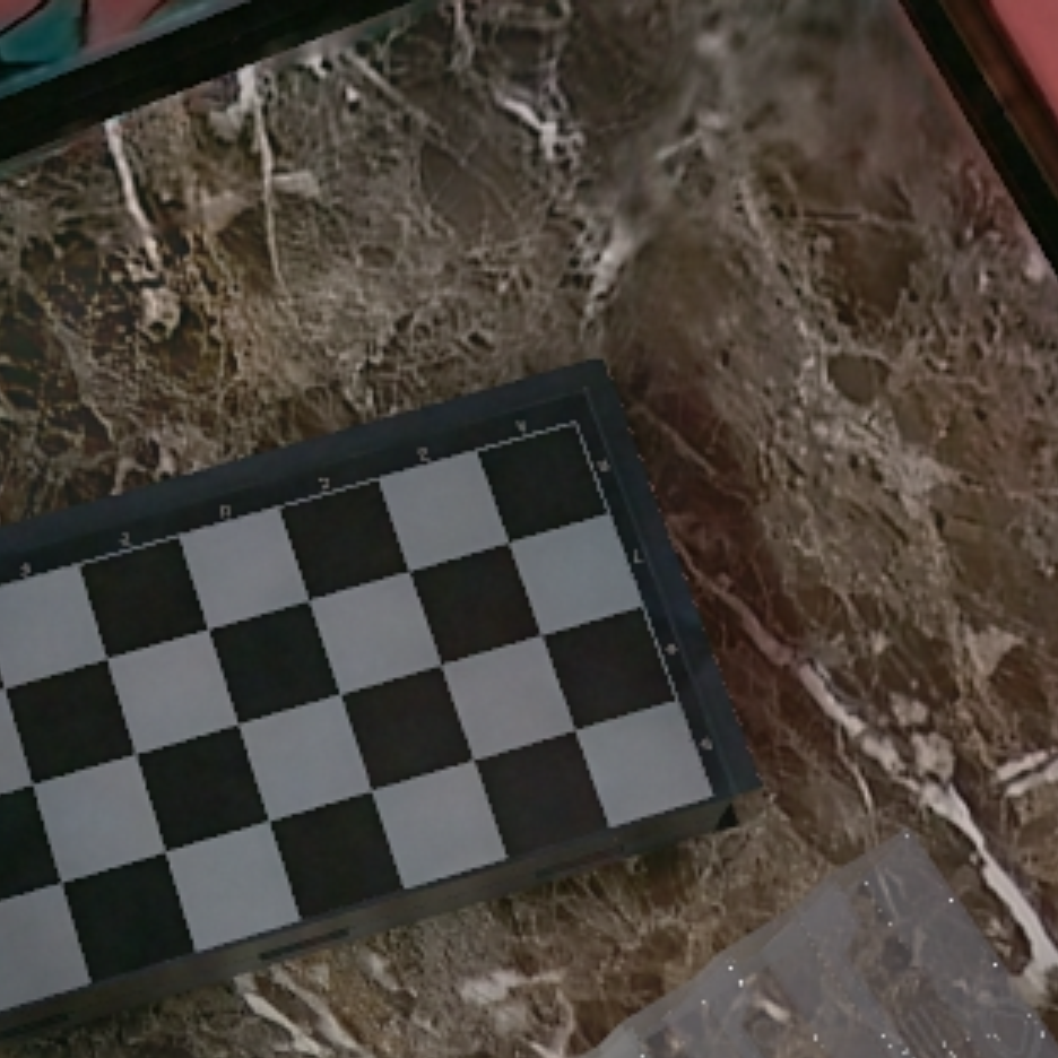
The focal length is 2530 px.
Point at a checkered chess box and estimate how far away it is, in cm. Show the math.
Location: (469, 683)
Edges: (160, 481), (303, 955)
Apparent size = √((303 - 160)² + (955 - 481)²) = 495 px
Real size ≈ 13.0 cm
Depth = focal length × real size / apparent size = 2530 × 13.0 / 495 = 66.4 cm
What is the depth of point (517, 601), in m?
0.659
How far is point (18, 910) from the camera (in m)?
0.636
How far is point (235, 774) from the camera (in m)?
0.646
